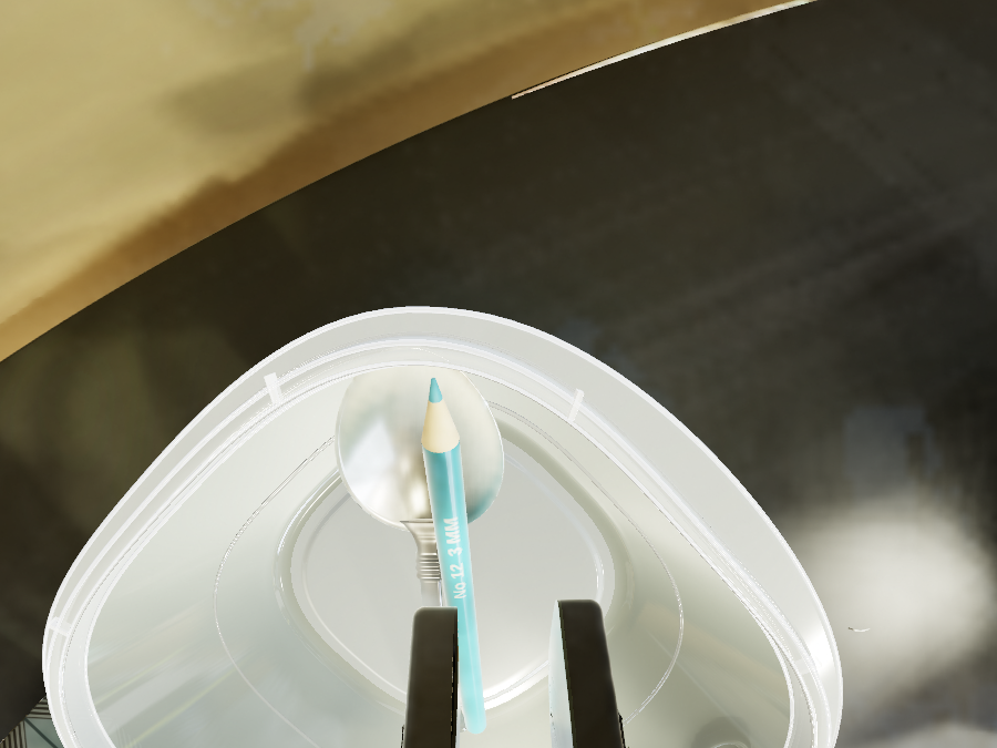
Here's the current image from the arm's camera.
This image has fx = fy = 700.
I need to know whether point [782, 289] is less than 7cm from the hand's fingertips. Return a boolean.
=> false
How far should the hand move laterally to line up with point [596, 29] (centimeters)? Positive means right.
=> +3.7
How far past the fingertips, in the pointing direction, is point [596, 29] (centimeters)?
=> 17.8
